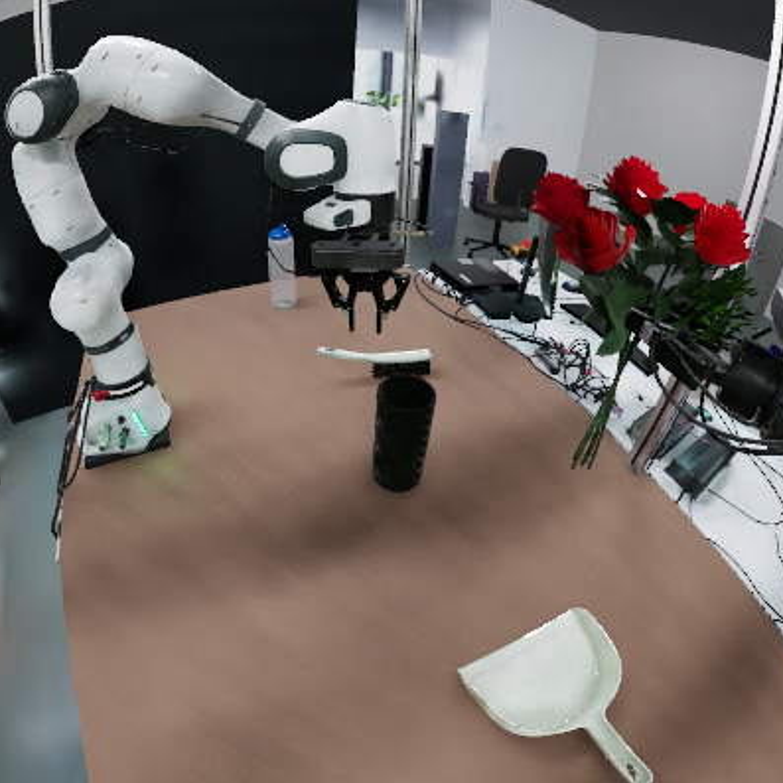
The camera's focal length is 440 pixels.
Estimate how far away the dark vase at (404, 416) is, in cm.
78.7
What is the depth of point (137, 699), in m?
0.494
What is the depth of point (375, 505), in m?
0.775
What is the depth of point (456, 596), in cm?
64.7
